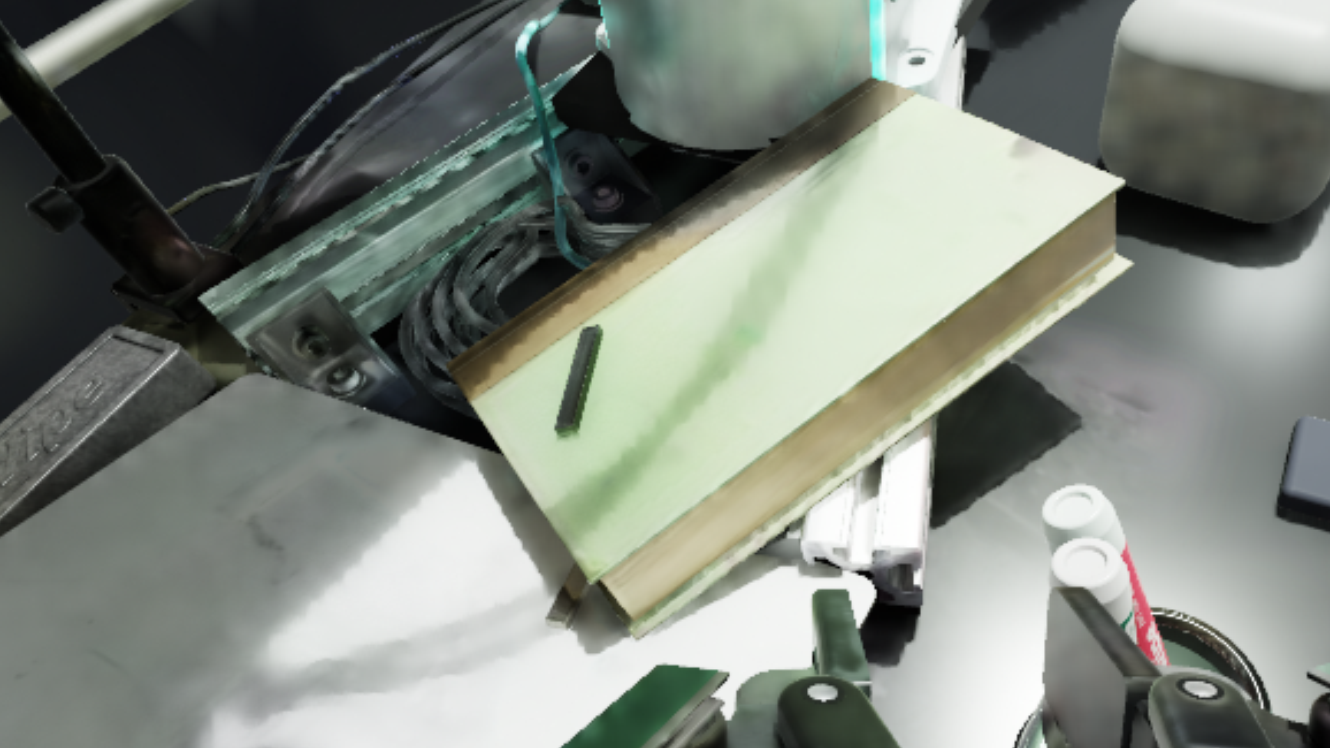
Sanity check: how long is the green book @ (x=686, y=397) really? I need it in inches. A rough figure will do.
approximately 8 inches
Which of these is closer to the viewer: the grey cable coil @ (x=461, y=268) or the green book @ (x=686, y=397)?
the green book
